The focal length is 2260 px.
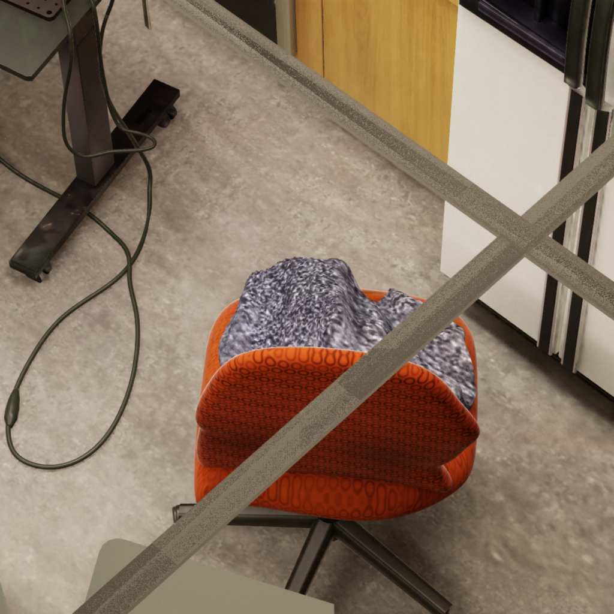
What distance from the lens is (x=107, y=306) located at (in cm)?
500.5

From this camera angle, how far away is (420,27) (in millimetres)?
4735

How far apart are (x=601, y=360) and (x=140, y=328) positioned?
3.355 ft

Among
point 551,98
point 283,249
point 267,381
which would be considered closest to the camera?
point 267,381

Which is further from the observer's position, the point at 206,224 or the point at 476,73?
the point at 206,224

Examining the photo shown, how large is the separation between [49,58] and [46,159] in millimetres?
832

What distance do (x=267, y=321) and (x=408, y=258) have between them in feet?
2.765

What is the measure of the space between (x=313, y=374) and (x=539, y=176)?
32.67 inches

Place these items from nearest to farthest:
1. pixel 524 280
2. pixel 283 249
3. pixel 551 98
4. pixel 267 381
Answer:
pixel 267 381, pixel 551 98, pixel 524 280, pixel 283 249

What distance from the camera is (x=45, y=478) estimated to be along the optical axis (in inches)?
186.80

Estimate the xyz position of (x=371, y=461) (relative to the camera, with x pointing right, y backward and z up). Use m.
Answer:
(0.116, -4.077, -0.280)

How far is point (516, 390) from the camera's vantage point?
4.856 meters

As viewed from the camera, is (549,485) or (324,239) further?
(324,239)

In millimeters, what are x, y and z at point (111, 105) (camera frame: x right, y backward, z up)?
(-407, -4702, 420)

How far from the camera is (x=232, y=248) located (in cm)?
509.3

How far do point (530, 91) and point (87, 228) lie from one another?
130.0 centimetres

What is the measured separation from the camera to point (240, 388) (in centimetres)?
386.5

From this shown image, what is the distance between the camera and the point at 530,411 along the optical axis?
189.95 inches

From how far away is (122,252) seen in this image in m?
5.092

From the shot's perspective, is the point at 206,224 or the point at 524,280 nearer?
the point at 524,280

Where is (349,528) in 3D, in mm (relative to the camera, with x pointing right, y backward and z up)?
(86, -4514, -443)

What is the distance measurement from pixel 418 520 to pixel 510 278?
53.8cm

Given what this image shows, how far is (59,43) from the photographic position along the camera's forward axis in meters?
4.453
